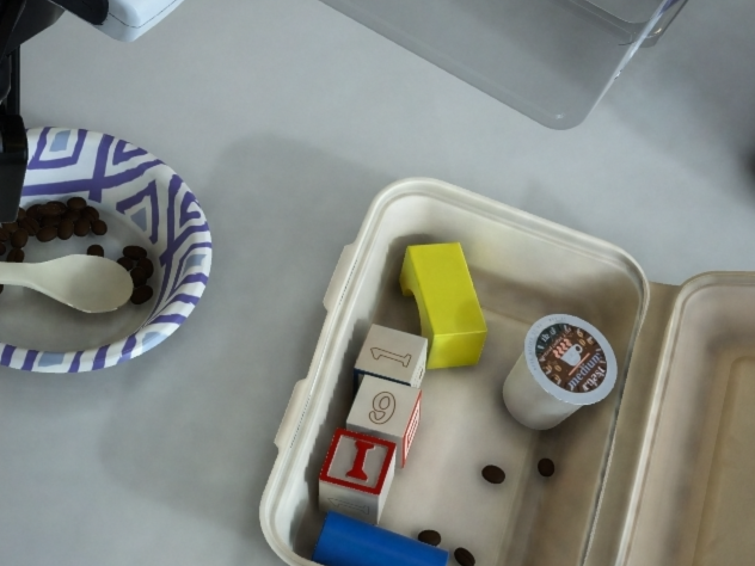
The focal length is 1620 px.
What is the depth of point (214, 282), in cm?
85.4
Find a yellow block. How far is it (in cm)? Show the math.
Pixel: (459, 345)
Opposite edges: (424, 244), (461, 365)
Apparent size = sqrt((461 - 424)^2 + (365 - 244)^2) = 127 px
Real size: about 6.7 cm
Depth = focal length * real size / apparent size = 1620 * 6.7 / 127 = 85.5 cm
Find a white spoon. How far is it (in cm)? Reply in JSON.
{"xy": [55, 280], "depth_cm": 81.9}
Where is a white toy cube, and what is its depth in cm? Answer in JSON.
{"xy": [384, 362], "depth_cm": 80.4}
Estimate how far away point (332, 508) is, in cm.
78.1
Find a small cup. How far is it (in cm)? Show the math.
Pixel: (556, 352)
Opposite edges: (538, 429), (587, 322)
Apparent size = sqrt((587 - 538)^2 + (429 - 322)^2) = 118 px
Real size: about 6.1 cm
Depth = focal length * real size / apparent size = 1620 * 6.1 / 118 = 83.7 cm
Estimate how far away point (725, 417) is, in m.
0.82
